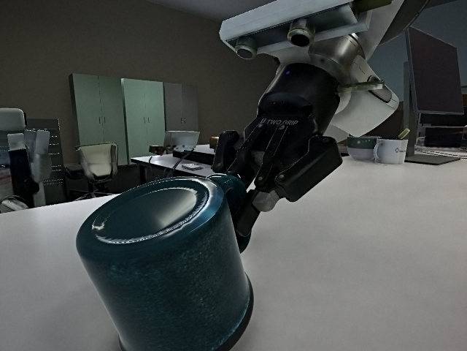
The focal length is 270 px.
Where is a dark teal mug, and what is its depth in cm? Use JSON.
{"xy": [182, 257], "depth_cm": 13.9}
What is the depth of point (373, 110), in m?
0.286
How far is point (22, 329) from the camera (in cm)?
20.7
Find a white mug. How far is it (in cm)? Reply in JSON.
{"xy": [392, 150], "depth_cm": 99.5}
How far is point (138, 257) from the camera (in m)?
0.133
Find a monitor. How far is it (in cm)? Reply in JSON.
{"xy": [440, 65], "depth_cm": 106.2}
